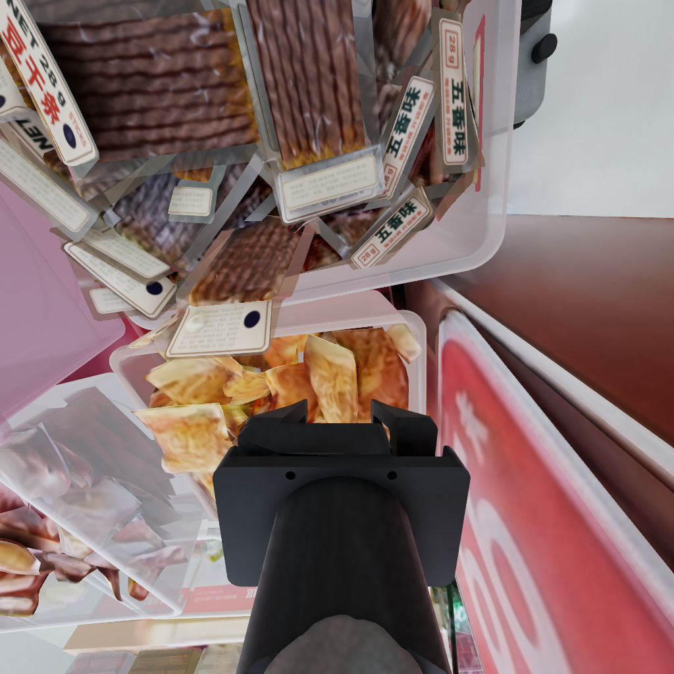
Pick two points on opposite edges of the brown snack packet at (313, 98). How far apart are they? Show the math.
True size ≈ 6.7 cm
Edges: (261, 109), (376, 86)
Size in pixels = sqrt((376 - 261)^2 + (109 - 86)^2) = 117 px
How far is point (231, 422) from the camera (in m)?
0.320
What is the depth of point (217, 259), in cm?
16.6
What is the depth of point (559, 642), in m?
0.118
